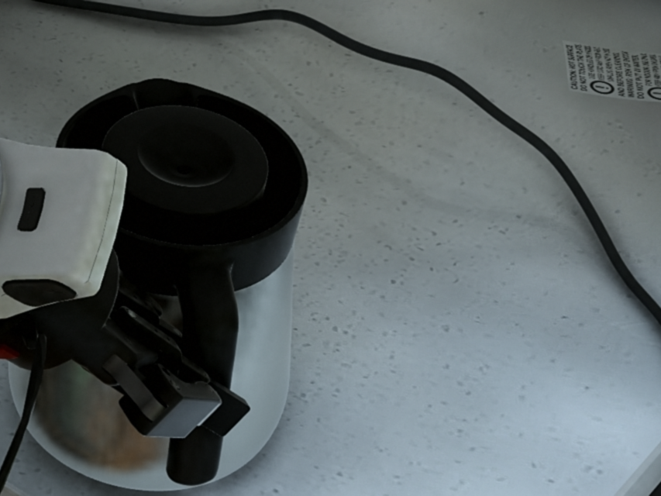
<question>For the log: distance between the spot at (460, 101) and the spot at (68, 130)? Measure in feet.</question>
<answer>1.3 feet</answer>
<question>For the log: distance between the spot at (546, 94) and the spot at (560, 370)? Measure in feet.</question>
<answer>0.8 feet</answer>
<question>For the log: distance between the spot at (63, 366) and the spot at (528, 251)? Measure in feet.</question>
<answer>1.1 feet</answer>
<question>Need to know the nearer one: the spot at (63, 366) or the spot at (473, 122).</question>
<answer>the spot at (63, 366)</answer>
